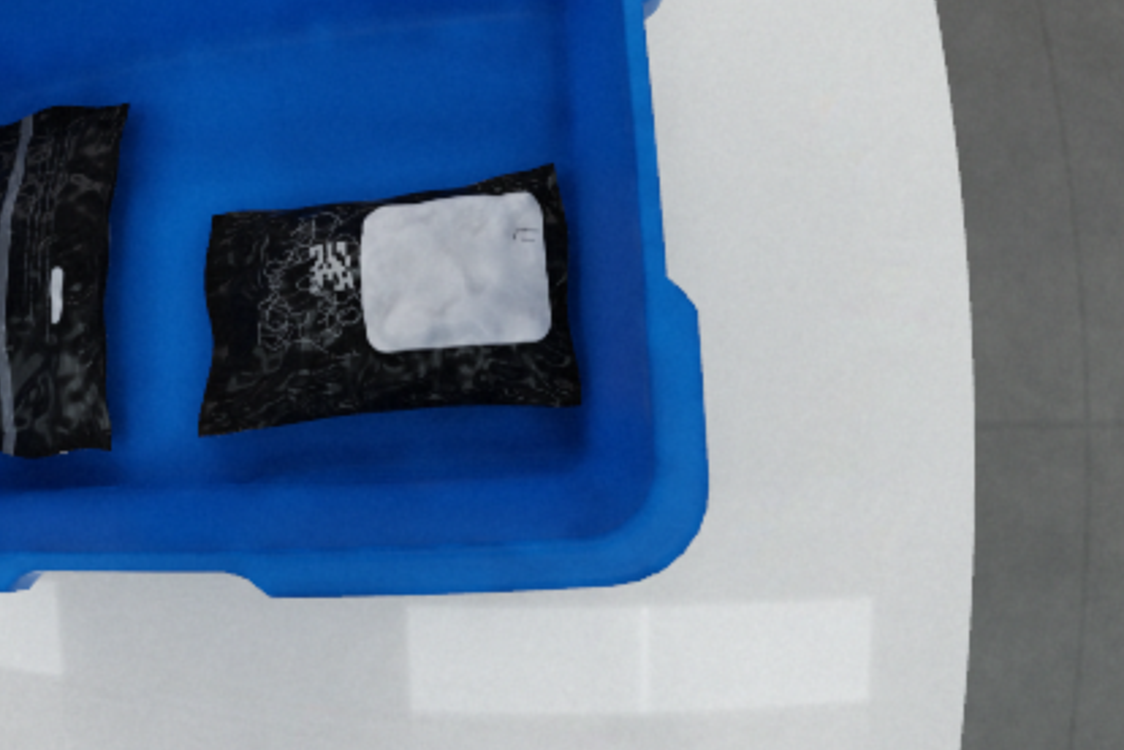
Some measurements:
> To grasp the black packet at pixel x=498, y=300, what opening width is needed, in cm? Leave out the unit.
7.1
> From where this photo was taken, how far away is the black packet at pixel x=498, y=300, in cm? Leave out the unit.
26.5
